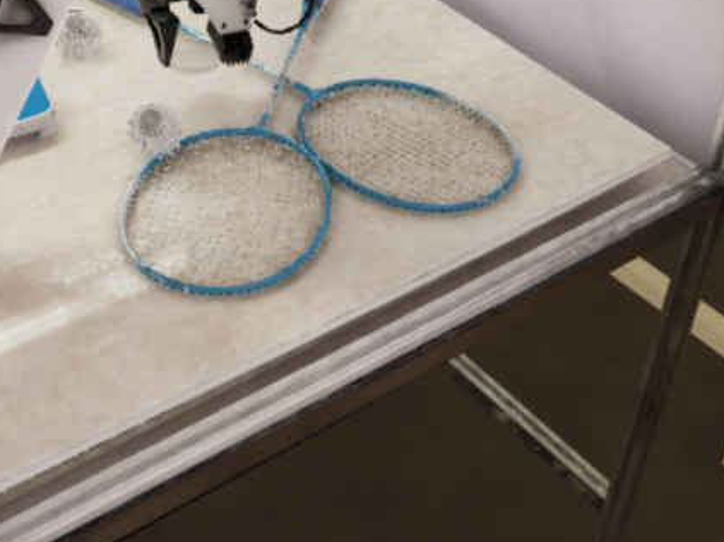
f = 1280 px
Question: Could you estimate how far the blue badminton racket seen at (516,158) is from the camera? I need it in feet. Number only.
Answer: 4.4

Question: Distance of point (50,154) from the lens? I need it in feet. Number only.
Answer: 4.2

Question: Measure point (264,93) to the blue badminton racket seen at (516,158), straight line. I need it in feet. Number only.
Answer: 1.0

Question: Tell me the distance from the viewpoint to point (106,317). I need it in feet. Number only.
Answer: 3.7

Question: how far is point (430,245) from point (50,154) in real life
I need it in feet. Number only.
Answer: 1.3

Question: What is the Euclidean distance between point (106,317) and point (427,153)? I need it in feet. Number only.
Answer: 1.3

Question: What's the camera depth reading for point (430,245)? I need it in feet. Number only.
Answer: 4.0

